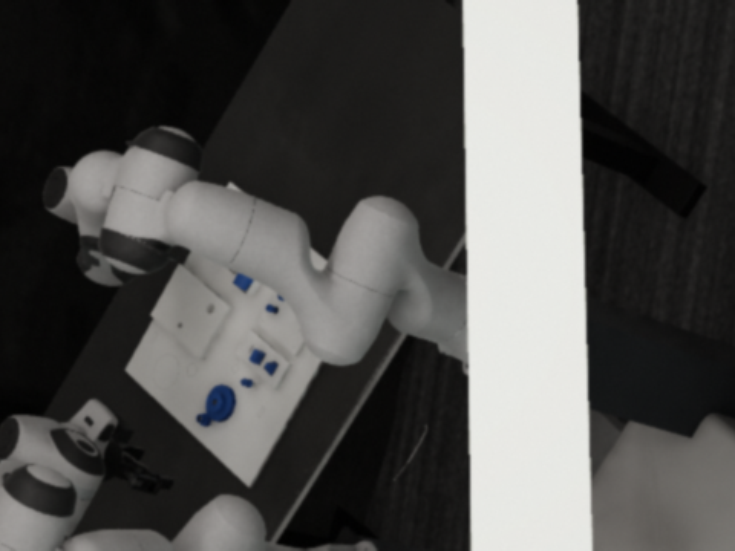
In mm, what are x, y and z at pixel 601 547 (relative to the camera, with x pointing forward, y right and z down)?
(4532, 401, 466)

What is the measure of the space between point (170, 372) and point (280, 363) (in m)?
0.263

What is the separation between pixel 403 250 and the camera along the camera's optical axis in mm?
3811

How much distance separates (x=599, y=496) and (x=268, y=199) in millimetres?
767

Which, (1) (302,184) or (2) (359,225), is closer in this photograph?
(2) (359,225)

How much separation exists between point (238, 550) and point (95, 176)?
58.6cm

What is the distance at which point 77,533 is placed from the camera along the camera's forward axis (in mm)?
4618

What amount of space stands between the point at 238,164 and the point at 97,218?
66.2 centimetres

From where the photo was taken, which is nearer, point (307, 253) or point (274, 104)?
point (307, 253)

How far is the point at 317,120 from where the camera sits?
4.447 metres

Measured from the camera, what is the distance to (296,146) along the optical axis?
446.7 centimetres

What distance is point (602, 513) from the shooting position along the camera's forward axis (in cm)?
454.4

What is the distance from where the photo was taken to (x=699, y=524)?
14.479 feet

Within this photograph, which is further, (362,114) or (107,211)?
(362,114)

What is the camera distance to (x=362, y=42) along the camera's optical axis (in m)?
4.418

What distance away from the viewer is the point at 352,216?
382.4 cm

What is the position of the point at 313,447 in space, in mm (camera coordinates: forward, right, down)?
(4303, -89, 281)

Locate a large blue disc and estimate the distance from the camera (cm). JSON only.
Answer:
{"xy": [222, 392], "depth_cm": 443.8}
